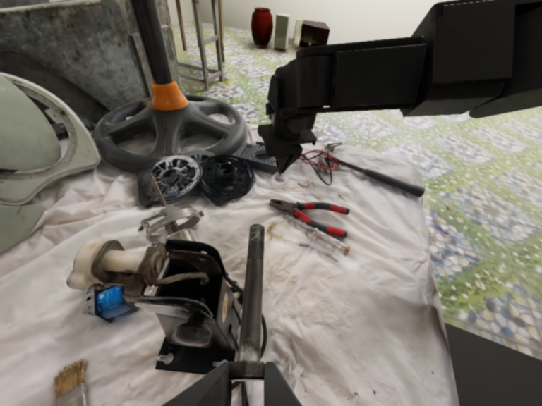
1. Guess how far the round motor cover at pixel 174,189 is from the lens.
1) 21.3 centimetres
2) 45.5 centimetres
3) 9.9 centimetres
2)
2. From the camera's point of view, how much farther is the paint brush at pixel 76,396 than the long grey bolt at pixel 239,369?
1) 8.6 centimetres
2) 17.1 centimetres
2)
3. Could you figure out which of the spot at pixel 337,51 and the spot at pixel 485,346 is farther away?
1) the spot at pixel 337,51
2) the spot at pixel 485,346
2)
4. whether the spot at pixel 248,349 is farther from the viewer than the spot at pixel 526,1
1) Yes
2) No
2)
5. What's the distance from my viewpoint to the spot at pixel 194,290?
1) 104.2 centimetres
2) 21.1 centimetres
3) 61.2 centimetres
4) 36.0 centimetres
2)
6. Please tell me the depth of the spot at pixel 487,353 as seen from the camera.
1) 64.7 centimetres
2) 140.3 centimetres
1)
